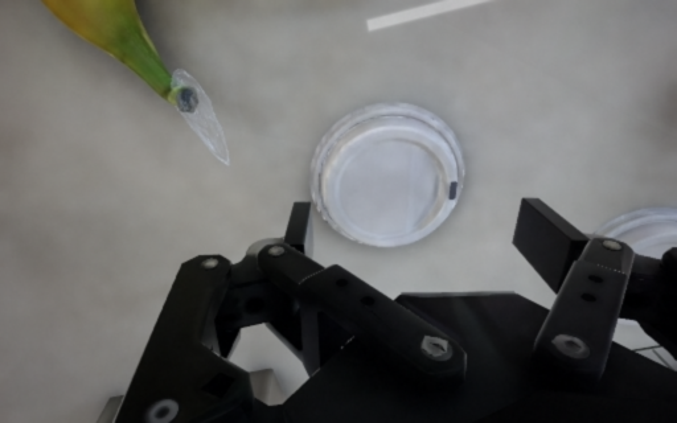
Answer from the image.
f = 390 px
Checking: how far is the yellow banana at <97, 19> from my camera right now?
163 millimetres
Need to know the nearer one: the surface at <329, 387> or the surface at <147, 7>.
the surface at <329, 387>
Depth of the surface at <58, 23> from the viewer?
191 millimetres
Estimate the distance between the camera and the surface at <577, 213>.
247 millimetres
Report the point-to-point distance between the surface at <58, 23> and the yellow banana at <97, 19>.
47 millimetres
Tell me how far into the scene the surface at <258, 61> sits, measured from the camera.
201 millimetres
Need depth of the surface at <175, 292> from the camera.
98 millimetres
